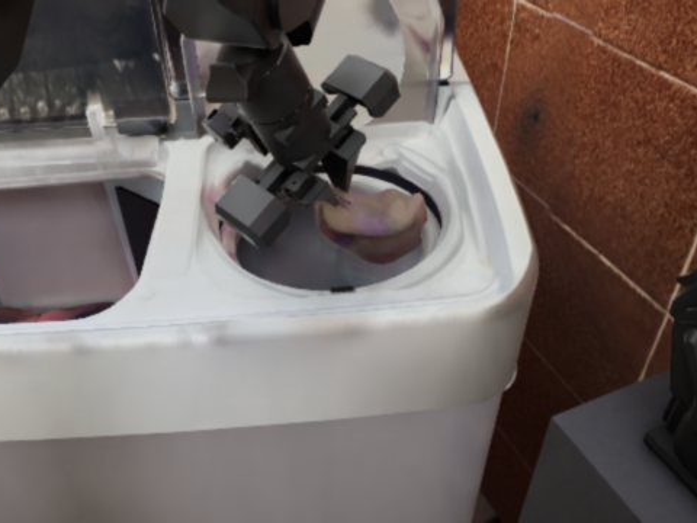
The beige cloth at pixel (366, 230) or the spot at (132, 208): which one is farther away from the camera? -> spot at (132, 208)
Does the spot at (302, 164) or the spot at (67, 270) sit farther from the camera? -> spot at (67, 270)
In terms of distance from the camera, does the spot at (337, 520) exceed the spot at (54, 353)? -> yes
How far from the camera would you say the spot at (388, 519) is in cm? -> 72.8
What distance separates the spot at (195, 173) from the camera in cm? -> 64.7
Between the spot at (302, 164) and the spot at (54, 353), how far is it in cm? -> 24.0
